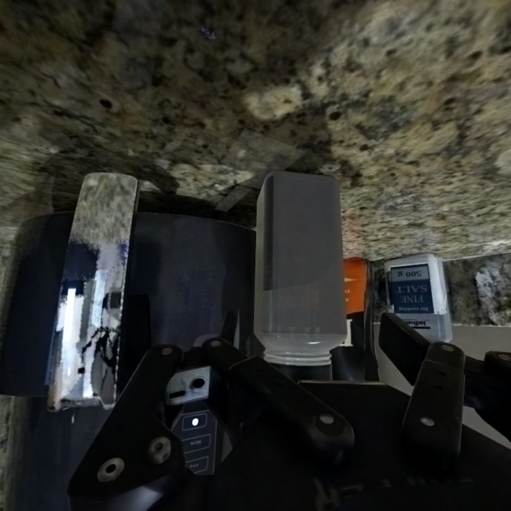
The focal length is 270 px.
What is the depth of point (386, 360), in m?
0.516
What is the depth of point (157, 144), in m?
0.173
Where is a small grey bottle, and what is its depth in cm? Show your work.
Location: (289, 280)
Endpoints: (300, 172), (300, 365)
Size in pixels = 365 - 172 = 193 px
True size ≈ 13.2 cm
Distance from the camera = focal length * true size / size in pixels = 270 * 13.2 / 193 = 18.5 cm
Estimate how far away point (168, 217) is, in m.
0.219
